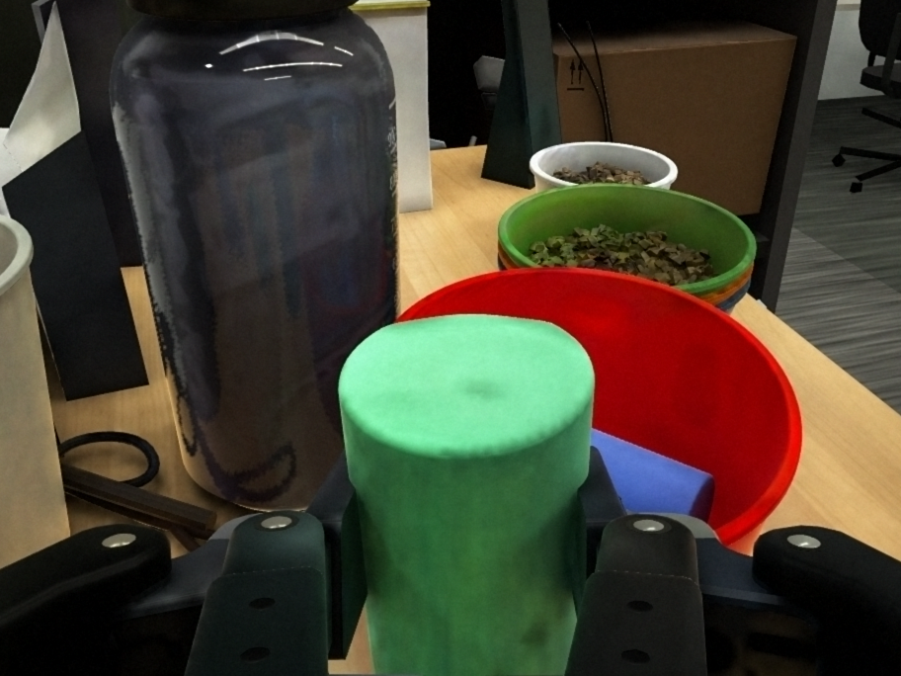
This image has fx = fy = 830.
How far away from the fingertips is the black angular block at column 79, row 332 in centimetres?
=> 28.6
